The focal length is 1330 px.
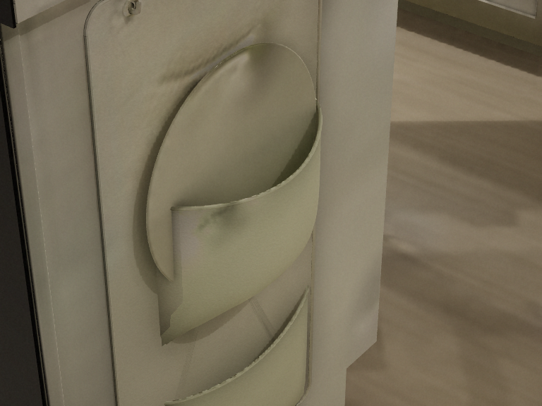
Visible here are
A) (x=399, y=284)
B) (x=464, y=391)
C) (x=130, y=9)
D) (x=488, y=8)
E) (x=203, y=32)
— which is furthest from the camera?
(x=488, y=8)

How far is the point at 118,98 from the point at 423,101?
156.4 centimetres

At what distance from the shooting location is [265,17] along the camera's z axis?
4.593ft

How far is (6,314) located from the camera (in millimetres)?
1306

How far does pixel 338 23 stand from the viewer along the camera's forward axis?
1.527 meters

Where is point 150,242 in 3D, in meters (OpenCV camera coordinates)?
(-0.123, 0.040, 1.356)

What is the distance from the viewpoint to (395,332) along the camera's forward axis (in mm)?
2153

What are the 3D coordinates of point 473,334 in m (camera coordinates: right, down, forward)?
(0.327, 0.213, 2.149)

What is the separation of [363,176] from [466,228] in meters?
0.714

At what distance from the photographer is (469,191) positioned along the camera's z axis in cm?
247.9

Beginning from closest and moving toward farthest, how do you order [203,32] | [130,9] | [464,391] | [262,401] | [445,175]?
[130,9] → [203,32] → [262,401] → [464,391] → [445,175]

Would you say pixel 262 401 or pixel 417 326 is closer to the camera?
pixel 262 401

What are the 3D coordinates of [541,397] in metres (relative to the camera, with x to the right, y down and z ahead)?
(0.414, 0.297, 2.031)

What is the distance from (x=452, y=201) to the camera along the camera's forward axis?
2.453 metres

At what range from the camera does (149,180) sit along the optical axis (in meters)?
1.343

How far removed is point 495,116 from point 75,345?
1.530 metres

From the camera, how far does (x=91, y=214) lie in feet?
4.240

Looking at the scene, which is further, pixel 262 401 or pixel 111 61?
pixel 262 401

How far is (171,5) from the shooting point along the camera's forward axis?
4.157ft

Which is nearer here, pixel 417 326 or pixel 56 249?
pixel 56 249

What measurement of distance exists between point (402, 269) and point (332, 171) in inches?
26.63

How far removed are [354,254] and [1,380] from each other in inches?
22.48

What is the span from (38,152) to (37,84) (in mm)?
68
